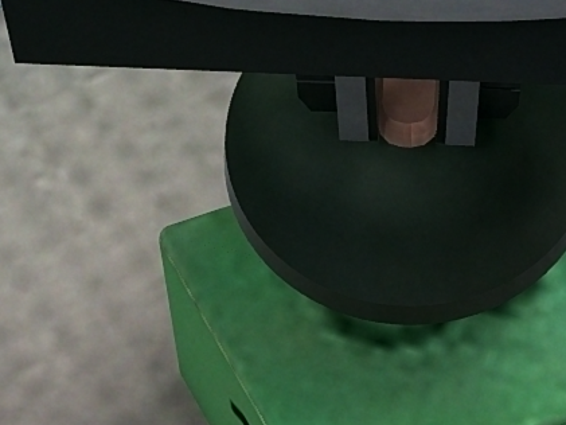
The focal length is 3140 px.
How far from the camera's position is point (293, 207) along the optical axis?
0.543 m

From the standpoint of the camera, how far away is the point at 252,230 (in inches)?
21.48

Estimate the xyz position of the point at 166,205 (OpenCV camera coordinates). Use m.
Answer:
(-0.025, -0.002, 0.666)

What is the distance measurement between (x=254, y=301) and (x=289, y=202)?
0.146 feet

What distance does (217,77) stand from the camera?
2.228ft

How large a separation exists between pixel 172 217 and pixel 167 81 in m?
0.033

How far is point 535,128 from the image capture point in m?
0.547

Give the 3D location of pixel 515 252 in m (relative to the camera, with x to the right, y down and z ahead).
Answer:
(0.040, 0.007, 0.539)

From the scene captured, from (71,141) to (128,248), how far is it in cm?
2.9

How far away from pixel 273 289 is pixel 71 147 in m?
0.103

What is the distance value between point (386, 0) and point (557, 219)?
208mm

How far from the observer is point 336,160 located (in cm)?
54.4

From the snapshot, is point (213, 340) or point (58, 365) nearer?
point (213, 340)

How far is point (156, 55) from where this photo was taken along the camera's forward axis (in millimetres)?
375

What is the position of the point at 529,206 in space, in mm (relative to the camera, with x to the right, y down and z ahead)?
(42, -1, 541)

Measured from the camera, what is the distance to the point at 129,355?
0.651 metres

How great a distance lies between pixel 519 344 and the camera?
1.895 feet

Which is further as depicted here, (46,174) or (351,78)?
(46,174)

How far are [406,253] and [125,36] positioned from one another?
17.3 cm

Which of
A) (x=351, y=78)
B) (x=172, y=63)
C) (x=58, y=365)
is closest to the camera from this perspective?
(x=172, y=63)

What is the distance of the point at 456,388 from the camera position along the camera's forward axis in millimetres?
574

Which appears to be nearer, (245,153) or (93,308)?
(245,153)

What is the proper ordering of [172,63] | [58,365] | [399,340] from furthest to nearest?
[58,365] → [399,340] → [172,63]
